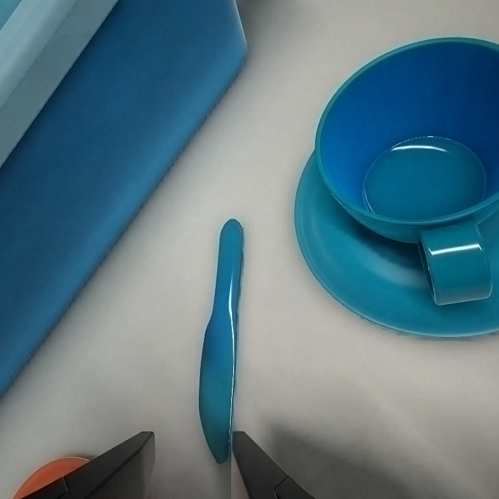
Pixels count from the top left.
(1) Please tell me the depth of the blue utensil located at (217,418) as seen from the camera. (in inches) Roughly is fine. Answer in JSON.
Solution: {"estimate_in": 6}
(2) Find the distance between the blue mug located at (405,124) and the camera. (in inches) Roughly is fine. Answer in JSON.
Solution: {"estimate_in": 5}
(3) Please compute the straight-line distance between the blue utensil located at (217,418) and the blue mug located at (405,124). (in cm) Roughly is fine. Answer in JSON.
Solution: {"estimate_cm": 14}
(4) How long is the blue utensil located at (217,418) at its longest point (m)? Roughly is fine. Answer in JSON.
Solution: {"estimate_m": 0.10}
